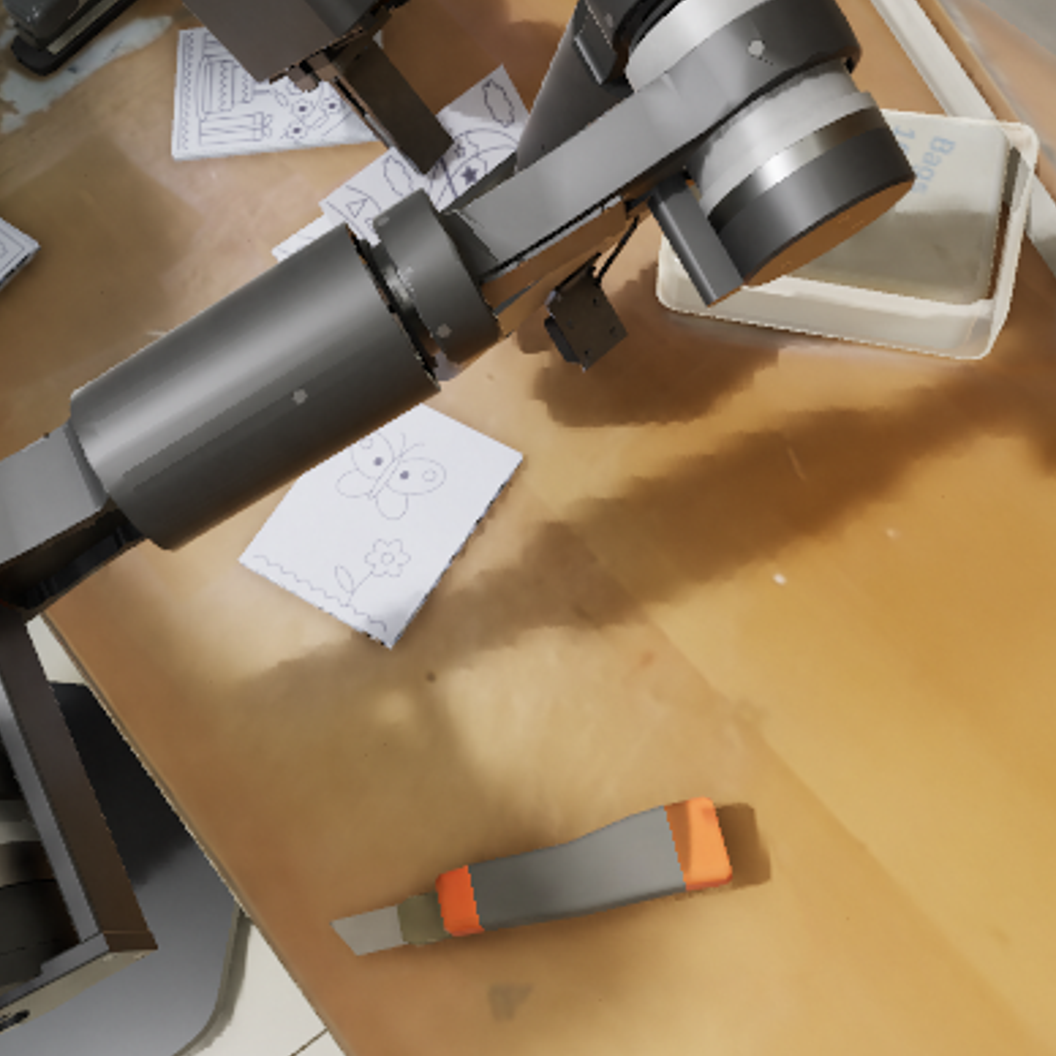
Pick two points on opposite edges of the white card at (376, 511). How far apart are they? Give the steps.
True span ≈ 11.8 cm
Endpoints: (315, 601), (443, 416)
Span in pixels = √((443 − 315)² + (601 − 416)²) = 225 px
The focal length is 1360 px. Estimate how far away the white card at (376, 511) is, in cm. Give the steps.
Depth = focal length × true span ÷ span in pixels = 1360 × 11.8 ÷ 225 = 71.3 cm
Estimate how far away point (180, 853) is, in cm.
146.8
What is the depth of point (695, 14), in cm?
37.9
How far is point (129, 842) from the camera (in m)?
1.480
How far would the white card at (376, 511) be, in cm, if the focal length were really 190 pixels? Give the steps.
Depth = focal length × true span ÷ span in pixels = 190 × 11.8 ÷ 225 = 10.0 cm
